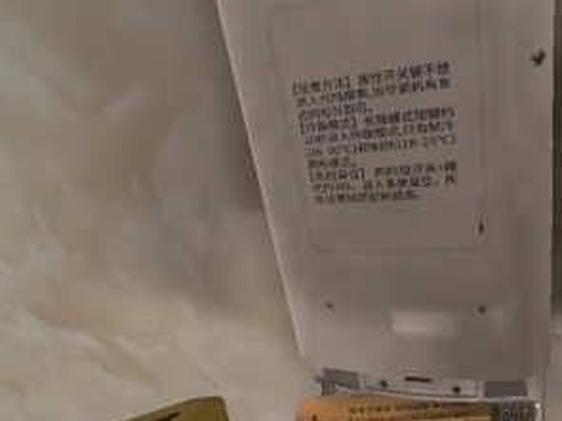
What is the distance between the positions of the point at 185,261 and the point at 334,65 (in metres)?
0.07

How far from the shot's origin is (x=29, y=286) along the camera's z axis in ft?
0.51

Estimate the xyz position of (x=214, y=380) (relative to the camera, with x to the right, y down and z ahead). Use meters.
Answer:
(-0.016, 0.053, 0.128)

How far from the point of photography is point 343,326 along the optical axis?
7.4 centimetres

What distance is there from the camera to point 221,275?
11.2 centimetres

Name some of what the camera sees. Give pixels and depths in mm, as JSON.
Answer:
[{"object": "gold battery", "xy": [467, 418], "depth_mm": 69}]

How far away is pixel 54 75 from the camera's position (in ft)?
0.39

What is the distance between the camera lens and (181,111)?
0.10 metres

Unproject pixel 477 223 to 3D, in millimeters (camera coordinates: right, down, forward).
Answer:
(32, 2, 55)

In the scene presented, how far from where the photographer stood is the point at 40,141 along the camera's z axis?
0.13 metres

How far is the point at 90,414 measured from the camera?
6.57 inches

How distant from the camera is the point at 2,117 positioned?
0.435ft

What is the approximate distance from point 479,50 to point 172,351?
122mm
